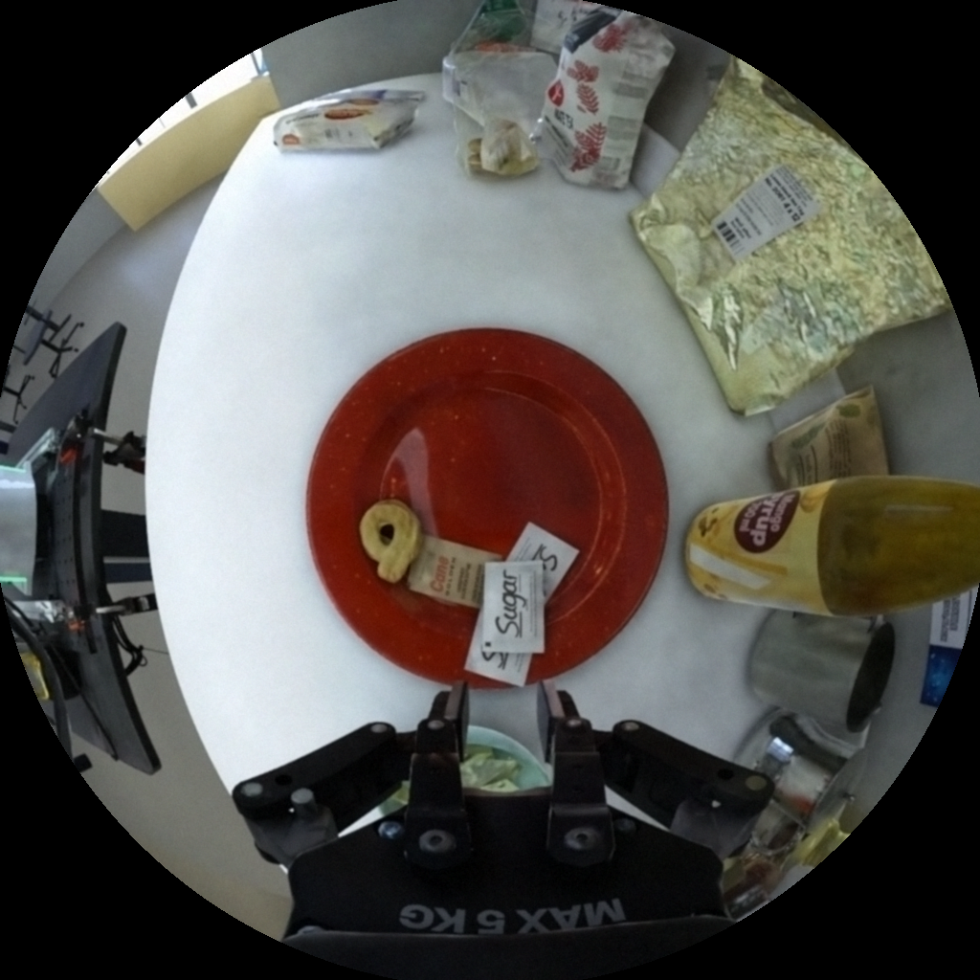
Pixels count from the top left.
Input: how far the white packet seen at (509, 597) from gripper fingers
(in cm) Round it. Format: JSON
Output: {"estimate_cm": 9}
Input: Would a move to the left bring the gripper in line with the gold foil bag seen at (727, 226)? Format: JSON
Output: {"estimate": false}
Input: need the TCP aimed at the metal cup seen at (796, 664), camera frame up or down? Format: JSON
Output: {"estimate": "down"}
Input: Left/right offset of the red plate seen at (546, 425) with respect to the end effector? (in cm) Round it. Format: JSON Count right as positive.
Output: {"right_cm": 4}
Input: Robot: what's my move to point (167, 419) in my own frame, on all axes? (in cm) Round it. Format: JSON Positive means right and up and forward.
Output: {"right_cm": -34, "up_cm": 18, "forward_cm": 9}
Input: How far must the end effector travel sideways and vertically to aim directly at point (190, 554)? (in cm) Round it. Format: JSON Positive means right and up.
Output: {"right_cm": -28, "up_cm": 5}
